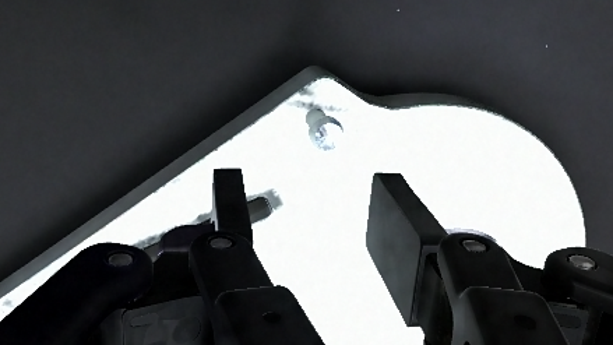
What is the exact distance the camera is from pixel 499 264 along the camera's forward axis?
0.124 metres

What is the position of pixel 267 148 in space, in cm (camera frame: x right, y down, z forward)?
(-1.6, -0.9, 25.2)

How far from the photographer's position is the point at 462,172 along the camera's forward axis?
0.271 meters

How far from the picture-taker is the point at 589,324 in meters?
0.128

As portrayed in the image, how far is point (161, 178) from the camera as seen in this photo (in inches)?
10.17

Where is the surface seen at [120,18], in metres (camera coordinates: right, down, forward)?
(-0.072, -0.059, 0.243)

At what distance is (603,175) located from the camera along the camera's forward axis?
308mm

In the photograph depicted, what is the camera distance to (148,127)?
261 millimetres

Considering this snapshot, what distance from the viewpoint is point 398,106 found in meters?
0.257

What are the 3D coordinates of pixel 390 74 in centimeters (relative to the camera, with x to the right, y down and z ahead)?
(3.2, -4.0, 27.2)

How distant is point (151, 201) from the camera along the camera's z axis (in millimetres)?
250

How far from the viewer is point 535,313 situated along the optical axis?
0.336 feet
